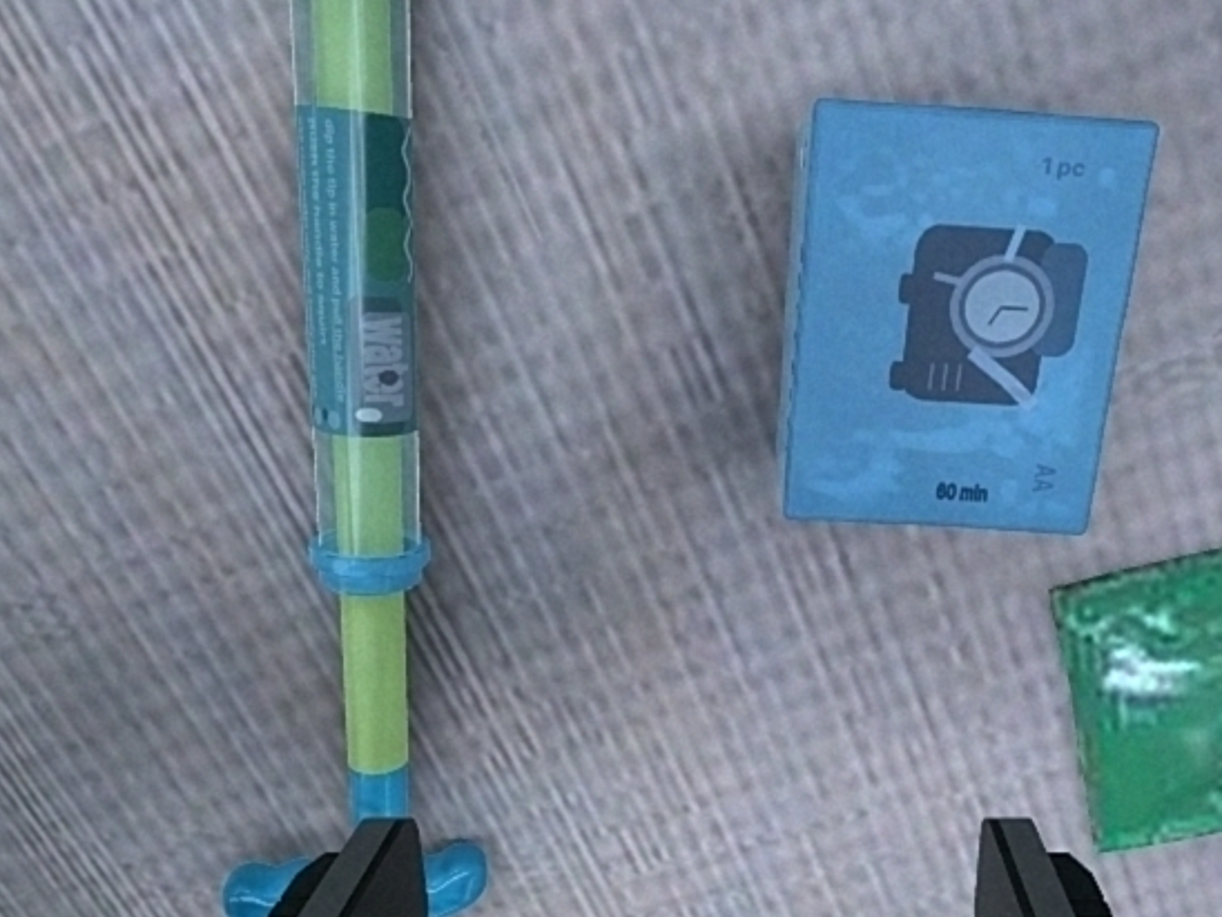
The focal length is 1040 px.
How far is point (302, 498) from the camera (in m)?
0.311
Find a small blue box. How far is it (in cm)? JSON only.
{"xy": [971, 380], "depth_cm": 22.2}
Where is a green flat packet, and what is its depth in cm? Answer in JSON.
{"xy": [1174, 748], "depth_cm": 33.4}
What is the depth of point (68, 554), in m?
0.317
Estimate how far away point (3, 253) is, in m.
0.287
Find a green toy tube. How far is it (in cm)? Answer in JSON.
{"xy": [375, 257], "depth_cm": 26.2}
